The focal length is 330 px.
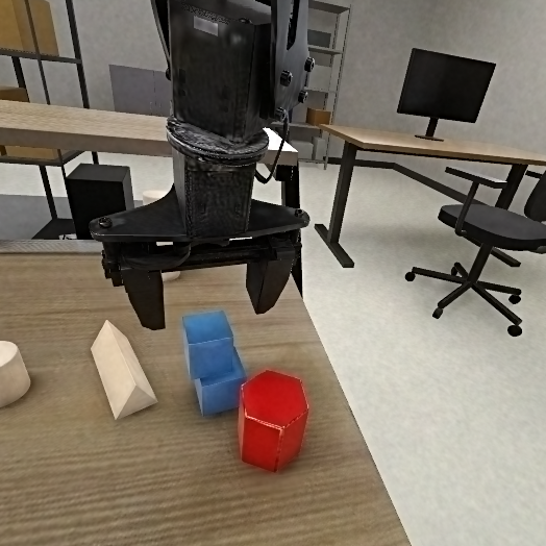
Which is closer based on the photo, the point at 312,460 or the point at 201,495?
the point at 201,495

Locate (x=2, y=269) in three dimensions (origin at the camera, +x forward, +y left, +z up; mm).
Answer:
(353, 272, 4)

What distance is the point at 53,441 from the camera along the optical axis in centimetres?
20.0

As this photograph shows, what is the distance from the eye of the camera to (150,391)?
229 millimetres

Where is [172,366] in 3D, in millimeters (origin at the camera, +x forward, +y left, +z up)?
(257, 76, -71)

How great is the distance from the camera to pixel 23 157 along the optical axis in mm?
1475

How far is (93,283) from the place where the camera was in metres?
0.344

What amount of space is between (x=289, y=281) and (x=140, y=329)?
0.165 m

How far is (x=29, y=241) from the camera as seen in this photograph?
41.7 cm

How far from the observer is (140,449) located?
19.9 centimetres

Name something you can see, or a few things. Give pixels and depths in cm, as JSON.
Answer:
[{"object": "wooden triangular prism", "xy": [108, 347], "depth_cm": 24.7}, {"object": "blue cube", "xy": [216, 340], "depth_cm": 20.0}]

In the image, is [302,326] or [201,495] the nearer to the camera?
[201,495]

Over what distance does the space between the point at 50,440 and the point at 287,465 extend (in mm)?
139

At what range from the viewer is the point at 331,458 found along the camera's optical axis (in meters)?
0.200

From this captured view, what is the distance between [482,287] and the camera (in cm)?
172.5

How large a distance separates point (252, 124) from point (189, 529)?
18.9 centimetres

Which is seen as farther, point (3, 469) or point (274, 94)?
point (3, 469)

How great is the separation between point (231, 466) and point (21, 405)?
14.0 cm
